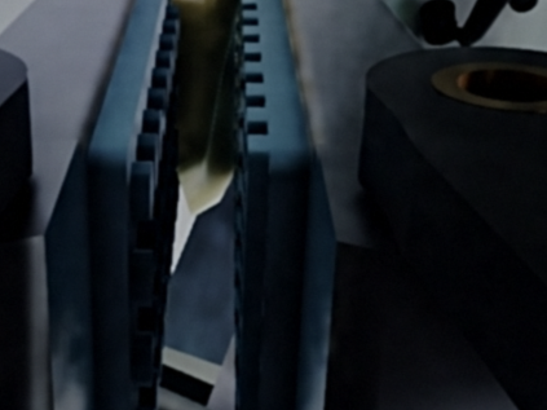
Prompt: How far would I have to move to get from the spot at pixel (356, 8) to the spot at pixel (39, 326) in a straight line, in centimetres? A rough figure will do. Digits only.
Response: 4

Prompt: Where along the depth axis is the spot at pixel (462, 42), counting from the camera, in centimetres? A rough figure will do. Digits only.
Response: 169

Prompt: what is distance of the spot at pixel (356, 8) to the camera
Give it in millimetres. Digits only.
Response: 76

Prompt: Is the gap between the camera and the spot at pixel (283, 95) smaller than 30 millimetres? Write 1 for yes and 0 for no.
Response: 0

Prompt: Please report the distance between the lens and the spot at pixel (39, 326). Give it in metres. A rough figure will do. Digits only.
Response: 0.04

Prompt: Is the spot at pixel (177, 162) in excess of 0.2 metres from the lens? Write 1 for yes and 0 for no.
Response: 0

